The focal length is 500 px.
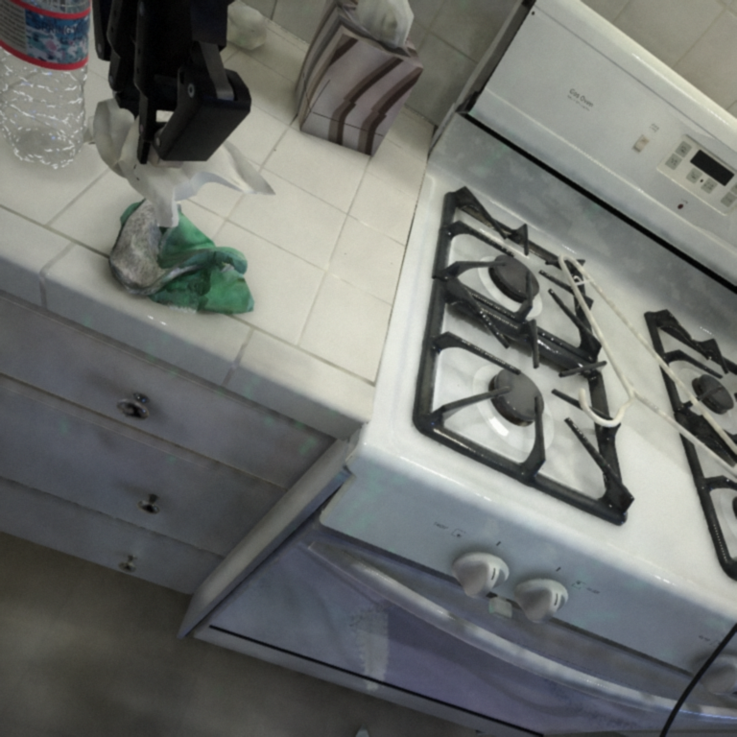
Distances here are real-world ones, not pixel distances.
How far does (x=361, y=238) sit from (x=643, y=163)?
44.4 centimetres

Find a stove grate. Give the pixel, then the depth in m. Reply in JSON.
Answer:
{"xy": [463, 196], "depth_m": 0.747}

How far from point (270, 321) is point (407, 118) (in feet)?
1.762

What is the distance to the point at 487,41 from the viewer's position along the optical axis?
0.746 metres

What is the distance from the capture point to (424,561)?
0.504m

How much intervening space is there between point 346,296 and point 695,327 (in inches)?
28.96

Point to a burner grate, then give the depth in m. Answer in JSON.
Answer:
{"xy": [424, 421], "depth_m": 0.465}

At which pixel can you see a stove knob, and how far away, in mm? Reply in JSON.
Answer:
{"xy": [539, 603], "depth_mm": 499}

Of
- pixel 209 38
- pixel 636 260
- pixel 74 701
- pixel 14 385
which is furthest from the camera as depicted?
pixel 74 701

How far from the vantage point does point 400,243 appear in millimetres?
614

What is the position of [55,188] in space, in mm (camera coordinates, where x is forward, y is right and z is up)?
(424, -266, 153)

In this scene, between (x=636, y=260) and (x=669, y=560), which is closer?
(x=669, y=560)

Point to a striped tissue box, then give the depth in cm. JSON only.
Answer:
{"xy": [358, 104], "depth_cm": 62.5}

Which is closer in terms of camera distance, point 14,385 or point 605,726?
point 14,385

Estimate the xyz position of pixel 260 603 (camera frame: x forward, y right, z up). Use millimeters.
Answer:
(715, -155, -336)

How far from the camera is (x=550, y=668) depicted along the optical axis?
559mm

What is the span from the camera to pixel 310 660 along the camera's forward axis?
35.38 inches

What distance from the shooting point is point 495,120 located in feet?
2.262

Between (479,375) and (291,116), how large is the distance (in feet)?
1.369

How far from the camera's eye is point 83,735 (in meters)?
0.921

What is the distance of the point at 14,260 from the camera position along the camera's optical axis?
0.372 m
